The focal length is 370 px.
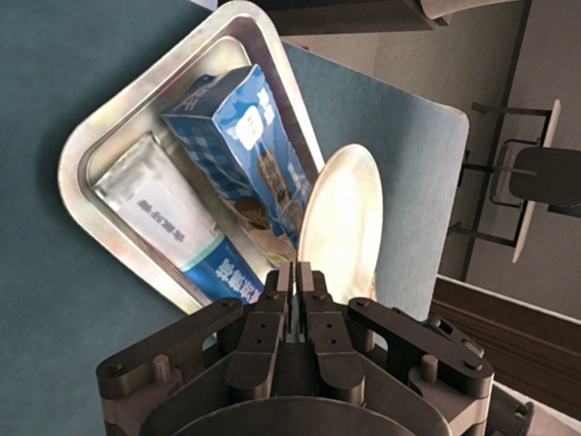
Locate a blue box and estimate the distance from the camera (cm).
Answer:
(249,174), 22.2 cm

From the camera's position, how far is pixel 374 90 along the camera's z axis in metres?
0.438

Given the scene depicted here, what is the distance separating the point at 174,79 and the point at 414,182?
1.652 ft

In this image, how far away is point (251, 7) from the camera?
0.237 metres

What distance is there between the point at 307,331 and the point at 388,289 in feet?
1.762

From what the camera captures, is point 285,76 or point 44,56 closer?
point 44,56

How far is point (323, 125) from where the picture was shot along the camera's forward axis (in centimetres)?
36.9

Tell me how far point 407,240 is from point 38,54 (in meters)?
0.626

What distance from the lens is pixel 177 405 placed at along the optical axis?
10.5 cm

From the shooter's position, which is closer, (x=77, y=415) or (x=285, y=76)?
(x=77, y=415)

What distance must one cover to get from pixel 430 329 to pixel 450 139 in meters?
0.500

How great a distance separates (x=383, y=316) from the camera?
0.475 feet

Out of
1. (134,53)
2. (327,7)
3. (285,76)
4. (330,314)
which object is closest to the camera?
(330,314)

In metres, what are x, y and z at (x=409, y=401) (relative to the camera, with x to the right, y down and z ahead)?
(0.033, 0.051, 0.105)

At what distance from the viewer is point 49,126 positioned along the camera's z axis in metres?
0.180

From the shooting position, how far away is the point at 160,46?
0.702 feet

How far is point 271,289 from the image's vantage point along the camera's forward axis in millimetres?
178

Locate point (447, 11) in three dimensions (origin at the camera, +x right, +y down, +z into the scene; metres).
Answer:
(0.208, -0.273, 0.476)
